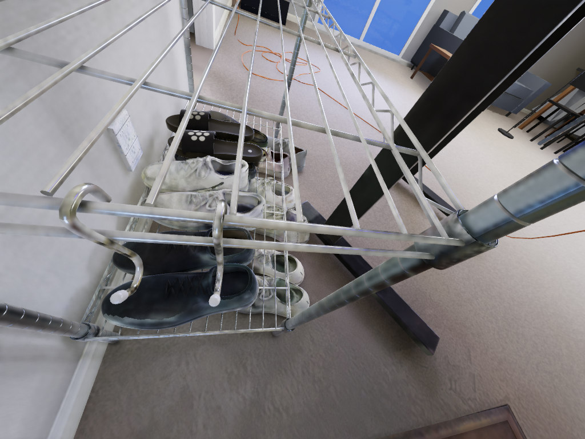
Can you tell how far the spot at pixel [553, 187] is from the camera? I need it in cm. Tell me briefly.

In camera coordinates, the spot at pixel [553, 187] has a depth of 8.7 centimetres.

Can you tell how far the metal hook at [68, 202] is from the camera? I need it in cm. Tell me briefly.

In camera coordinates, the metal hook at [68, 202] has a depth of 6.2 centimetres.

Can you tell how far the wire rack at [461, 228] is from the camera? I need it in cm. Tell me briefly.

In camera coordinates, the wire rack at [461, 228] has a depth of 11.7 centimetres.

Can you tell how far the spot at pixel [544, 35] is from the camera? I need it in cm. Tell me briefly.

In camera coordinates, the spot at pixel [544, 35] has a depth of 26.0 centimetres.

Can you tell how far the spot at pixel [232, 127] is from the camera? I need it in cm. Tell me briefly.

In camera coordinates, the spot at pixel [232, 127] has a depth of 70.3 centimetres.

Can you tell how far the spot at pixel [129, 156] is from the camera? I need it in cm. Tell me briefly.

In camera coordinates, the spot at pixel [129, 156] has a depth of 48.5 centimetres.

